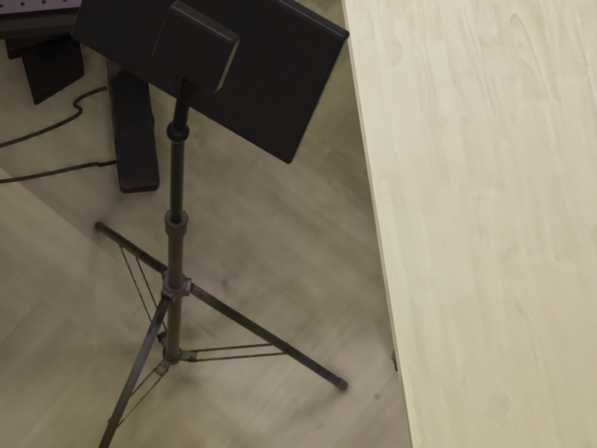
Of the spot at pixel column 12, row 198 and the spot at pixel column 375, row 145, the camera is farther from the spot at pixel column 12, row 198.
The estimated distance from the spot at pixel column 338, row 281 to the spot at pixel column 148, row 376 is 41 cm.
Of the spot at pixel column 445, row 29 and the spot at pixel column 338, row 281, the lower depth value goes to the spot at pixel column 445, row 29.
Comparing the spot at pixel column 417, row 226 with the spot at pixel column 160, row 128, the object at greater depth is the spot at pixel column 160, row 128.
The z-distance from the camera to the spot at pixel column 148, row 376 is 301 cm.
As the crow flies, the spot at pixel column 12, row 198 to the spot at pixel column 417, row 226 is 100 cm.
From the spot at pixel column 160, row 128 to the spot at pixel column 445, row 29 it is 83 cm.
